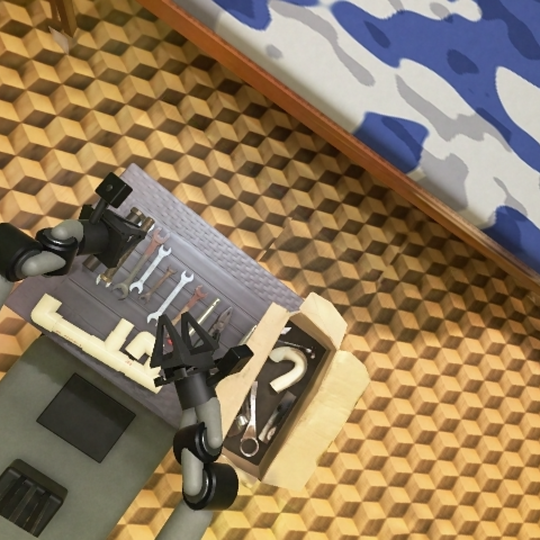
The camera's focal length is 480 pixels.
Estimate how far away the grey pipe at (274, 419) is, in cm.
102.0
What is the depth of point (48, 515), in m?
1.142
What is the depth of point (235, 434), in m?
1.036
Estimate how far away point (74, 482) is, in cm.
124.0
